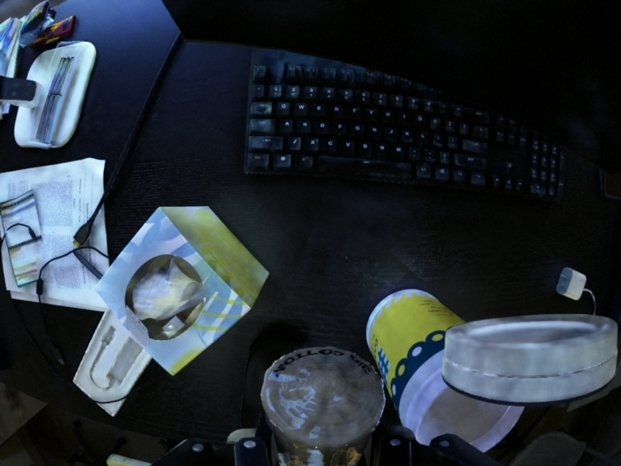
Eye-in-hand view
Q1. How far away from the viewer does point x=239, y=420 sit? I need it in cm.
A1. 38.5 cm

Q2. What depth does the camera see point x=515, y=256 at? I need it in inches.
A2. 14.3 in

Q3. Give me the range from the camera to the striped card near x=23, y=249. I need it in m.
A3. 0.350 m

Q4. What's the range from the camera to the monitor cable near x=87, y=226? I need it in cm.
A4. 34.3 cm

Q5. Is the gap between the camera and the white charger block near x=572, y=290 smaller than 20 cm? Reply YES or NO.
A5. NO

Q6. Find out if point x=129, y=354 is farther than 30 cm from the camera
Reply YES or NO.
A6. YES

